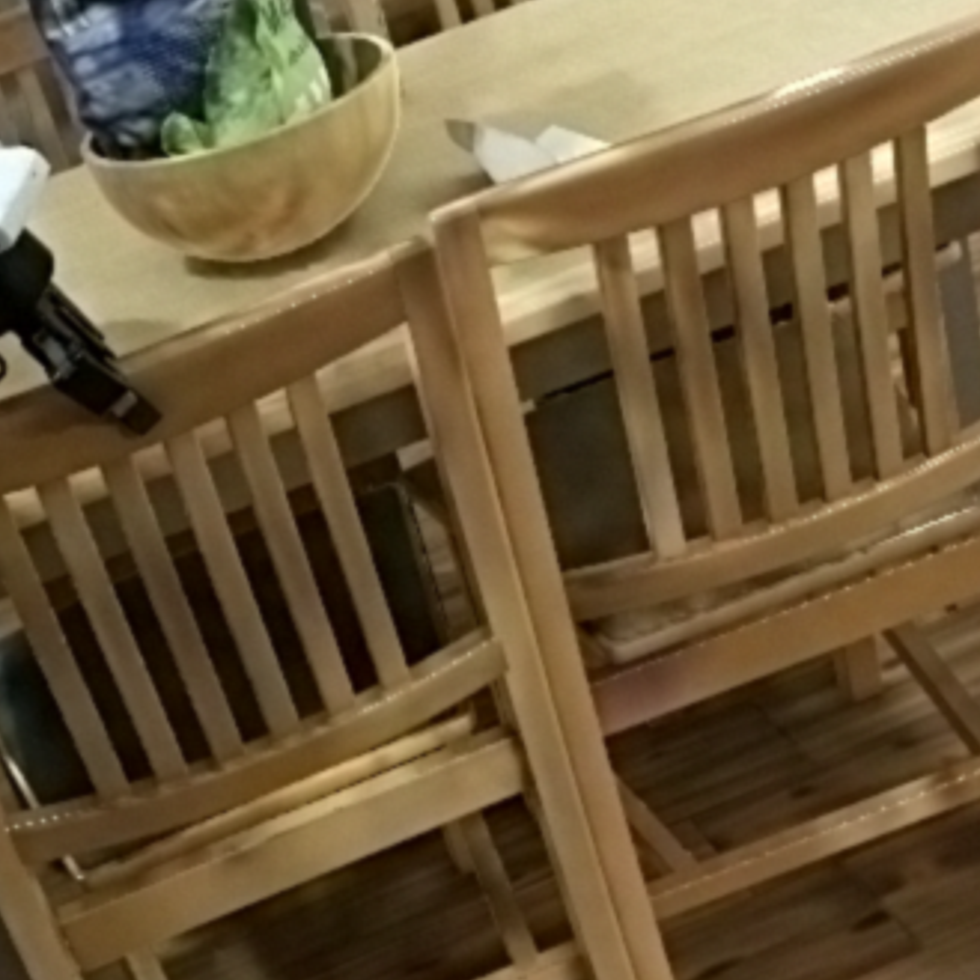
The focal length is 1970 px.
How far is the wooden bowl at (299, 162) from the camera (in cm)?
163.4
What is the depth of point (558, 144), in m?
1.700
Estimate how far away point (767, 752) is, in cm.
216.9
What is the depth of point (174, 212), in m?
1.611
